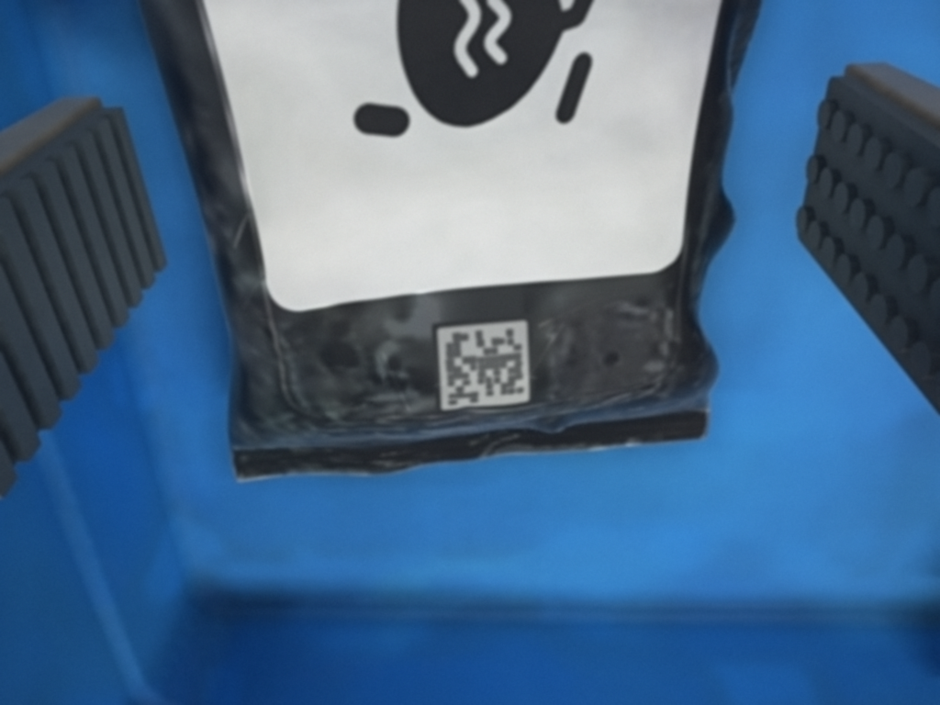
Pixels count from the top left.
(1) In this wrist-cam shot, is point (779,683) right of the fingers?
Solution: Yes.
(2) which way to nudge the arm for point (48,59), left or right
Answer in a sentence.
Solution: Relative to the gripper, point (48,59) is on the left.
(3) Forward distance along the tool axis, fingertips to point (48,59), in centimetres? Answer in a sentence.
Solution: The axial distance from the jaws to point (48,59) is 2.4 centimetres.
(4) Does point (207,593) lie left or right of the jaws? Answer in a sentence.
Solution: In the photo, point (207,593) is found to the left of the gripper.
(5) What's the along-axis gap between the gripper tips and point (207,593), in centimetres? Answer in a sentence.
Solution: In the pointing direction, the distance still to close between the jaws and point (207,593) is 2.6 centimetres.
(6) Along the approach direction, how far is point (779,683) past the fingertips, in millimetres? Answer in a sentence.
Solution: The forward distance from the fingertips along the tool axis to point (779,683) is 10 millimetres.
